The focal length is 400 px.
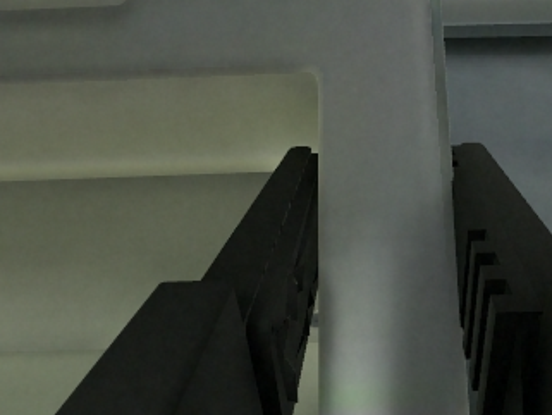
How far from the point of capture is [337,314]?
52 mm

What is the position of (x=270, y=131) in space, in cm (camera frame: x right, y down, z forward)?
(0.0, -1.7, 8.8)

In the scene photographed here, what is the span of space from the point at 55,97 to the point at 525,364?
0.077 metres

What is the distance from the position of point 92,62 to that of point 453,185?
5.5 cm

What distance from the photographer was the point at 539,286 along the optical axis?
32 mm

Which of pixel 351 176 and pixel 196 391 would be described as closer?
pixel 196 391

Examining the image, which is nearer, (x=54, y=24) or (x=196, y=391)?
(x=196, y=391)

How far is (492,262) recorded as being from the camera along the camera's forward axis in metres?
0.037

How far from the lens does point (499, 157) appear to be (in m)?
0.127

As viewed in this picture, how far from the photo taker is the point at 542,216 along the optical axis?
120 millimetres

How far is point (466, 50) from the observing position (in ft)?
0.440

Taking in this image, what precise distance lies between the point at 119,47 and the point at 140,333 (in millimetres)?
49

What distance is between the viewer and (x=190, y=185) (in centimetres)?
13.7

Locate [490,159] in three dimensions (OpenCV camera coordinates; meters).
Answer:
(0.033, -0.007, 0.054)

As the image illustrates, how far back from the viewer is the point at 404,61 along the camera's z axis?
53 mm

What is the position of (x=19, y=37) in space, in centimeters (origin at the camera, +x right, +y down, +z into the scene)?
(-3.6, -2.6, 7.0)

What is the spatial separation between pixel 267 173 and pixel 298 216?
81 mm

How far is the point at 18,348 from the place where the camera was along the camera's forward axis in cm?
14.6

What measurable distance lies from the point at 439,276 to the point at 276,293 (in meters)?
0.022

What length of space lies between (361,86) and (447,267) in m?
0.028
